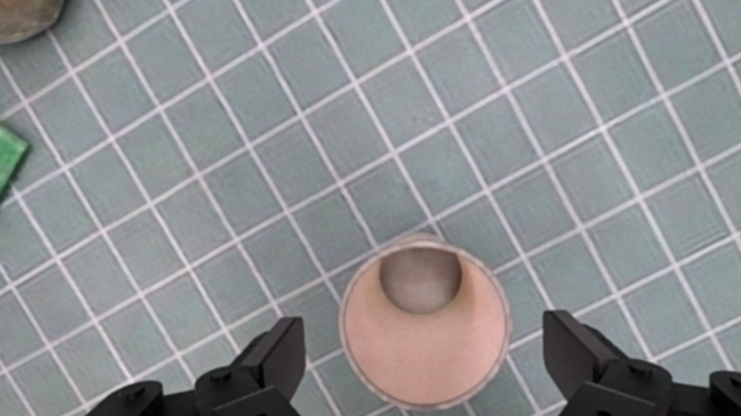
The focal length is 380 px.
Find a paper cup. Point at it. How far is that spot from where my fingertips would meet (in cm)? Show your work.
Where the fingertips would meet: pixel (421, 333), depth ≈ 14.3 cm
Paper cup: pixel (446, 301), depth ≈ 23.5 cm
Ahead = object depth - fingertip depth = 23.5 - 14.3 = 9.2 cm
Right of the fingertips ≈ 2.3 cm
Down from the fingertips ≈ 1.2 cm
Distance = sqrt(ahead^2 + right^2 + down^2) = sqrt(9.2^2 + 2.3^2 + 1.2^2) = 9.6 cm
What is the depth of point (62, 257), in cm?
25.1
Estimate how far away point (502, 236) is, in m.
0.234
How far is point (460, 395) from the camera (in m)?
0.158
